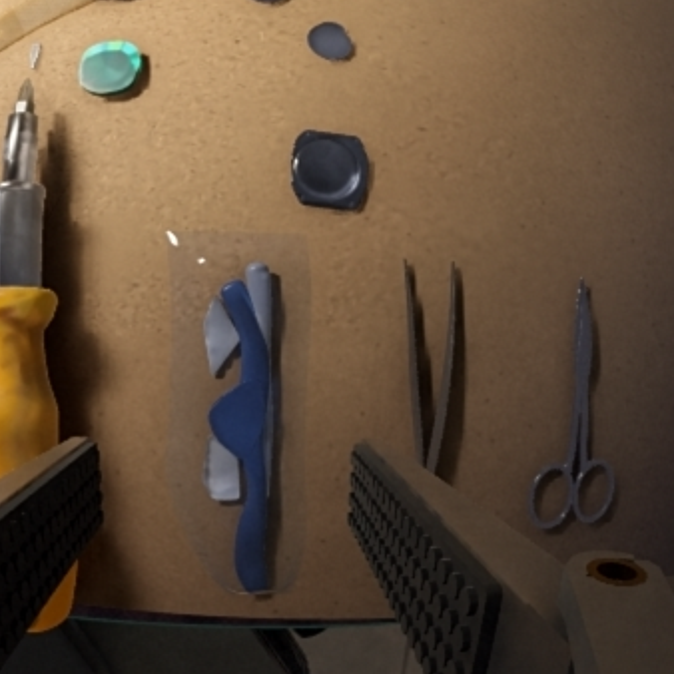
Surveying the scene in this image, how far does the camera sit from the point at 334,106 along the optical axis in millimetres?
170

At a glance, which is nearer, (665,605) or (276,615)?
(665,605)

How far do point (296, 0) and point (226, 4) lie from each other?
0.079 feet

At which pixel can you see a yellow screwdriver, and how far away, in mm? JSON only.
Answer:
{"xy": [12, 316], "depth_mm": 129}

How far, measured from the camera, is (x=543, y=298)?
0.602ft

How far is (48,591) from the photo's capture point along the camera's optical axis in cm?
7.2

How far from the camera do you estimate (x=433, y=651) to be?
0.062 meters

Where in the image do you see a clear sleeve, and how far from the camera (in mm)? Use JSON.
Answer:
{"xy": [258, 312], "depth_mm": 158}

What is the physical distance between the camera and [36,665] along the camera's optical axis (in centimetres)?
43.2

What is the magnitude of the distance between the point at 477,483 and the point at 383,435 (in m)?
0.039

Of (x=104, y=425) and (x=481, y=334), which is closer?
(x=104, y=425)

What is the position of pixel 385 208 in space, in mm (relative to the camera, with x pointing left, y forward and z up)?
(-16, 173, 42)

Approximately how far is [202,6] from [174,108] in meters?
0.042

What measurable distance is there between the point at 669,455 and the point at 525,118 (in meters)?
0.144

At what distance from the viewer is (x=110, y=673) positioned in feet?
1.739

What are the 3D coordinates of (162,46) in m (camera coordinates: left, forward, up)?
(0.055, 0.160, 0.101)

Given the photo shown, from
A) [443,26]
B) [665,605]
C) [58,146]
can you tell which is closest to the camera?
[665,605]

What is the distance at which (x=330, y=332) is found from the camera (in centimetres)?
17.1

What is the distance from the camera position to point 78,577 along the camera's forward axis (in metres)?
0.158
